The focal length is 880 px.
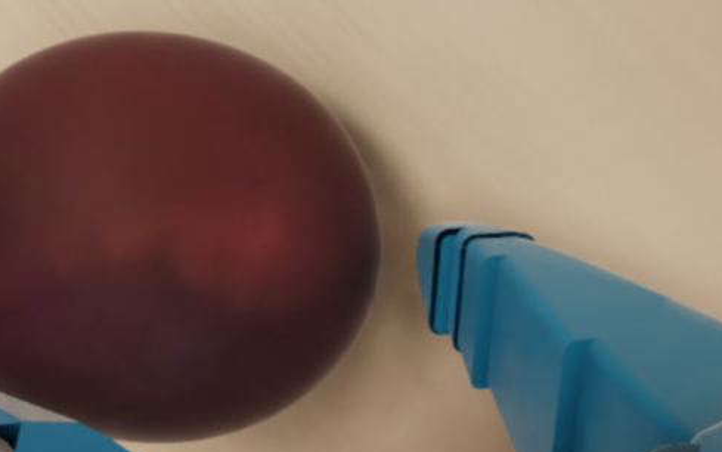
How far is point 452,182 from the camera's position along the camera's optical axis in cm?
12.0

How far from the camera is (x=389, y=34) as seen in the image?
0.117 metres

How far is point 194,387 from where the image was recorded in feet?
0.292

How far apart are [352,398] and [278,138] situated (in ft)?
0.190

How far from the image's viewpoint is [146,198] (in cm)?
8.2

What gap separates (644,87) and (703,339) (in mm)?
49

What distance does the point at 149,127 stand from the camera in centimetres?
8.3

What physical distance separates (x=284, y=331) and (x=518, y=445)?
0.026 m

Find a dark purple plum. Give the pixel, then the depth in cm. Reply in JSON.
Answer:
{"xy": [192, 235], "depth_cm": 8.3}

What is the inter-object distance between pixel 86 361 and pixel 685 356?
0.054 m

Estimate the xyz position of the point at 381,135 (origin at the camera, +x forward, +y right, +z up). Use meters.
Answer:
(0.121, 0.003, 0.012)

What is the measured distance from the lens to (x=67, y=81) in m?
0.086

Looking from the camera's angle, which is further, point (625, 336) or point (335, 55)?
point (335, 55)

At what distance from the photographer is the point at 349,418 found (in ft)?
0.449

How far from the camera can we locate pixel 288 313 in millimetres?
90

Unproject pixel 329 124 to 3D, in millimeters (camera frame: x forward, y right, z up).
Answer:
(99, -4, 11)

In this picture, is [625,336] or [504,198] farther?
[504,198]

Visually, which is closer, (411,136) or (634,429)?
(634,429)
